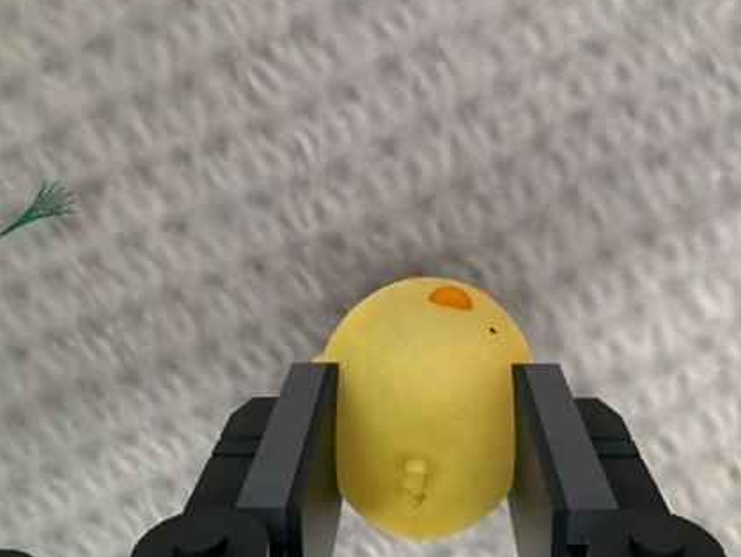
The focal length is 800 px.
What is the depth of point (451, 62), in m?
0.135
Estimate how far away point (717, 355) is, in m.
0.147
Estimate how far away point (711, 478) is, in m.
0.153
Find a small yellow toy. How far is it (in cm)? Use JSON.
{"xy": [447, 385], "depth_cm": 10.5}
